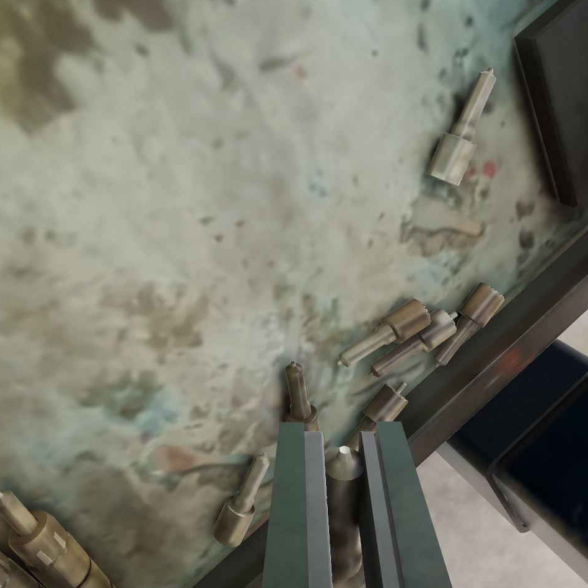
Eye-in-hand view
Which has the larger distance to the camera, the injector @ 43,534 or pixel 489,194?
pixel 489,194
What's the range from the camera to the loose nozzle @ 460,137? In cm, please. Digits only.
22.5
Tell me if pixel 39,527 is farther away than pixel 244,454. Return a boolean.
False
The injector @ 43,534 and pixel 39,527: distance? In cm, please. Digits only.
0.3
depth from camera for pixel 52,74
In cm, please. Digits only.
16.3
